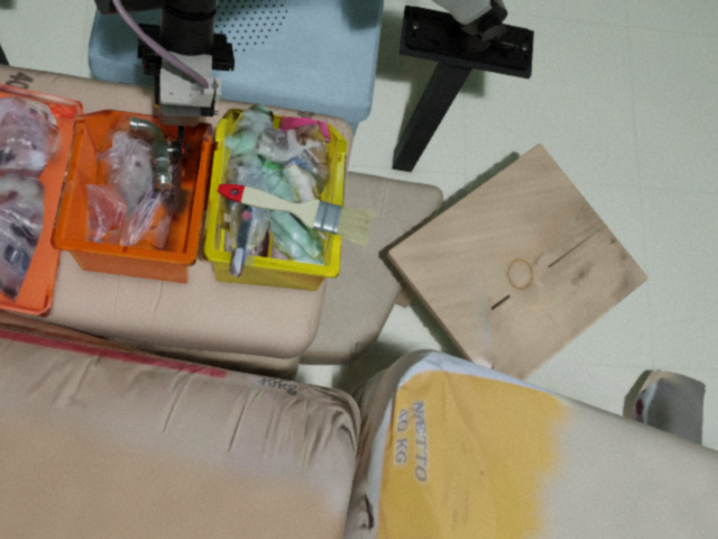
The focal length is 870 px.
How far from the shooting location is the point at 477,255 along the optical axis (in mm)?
1479

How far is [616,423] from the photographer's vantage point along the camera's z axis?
40.01 inches

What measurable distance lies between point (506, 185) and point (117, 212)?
712 mm

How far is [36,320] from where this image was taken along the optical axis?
1111 mm

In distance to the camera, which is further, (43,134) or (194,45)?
(43,134)

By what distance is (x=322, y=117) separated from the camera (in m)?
1.27

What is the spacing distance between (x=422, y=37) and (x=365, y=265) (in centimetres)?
45.6

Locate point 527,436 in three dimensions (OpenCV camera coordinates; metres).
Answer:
(0.194, 0.191, 0.988)

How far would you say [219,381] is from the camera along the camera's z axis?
2.983 ft

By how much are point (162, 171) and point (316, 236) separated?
221 millimetres

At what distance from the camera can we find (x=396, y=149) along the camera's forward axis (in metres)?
1.79

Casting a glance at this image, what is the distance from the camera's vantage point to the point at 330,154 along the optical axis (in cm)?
118.9

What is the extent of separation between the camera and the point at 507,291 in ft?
4.83

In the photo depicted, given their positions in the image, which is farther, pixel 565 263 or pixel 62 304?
pixel 565 263

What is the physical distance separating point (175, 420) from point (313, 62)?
0.74 metres

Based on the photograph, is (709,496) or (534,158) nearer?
(709,496)

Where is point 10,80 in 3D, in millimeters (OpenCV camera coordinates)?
(-482, -262, 1214)
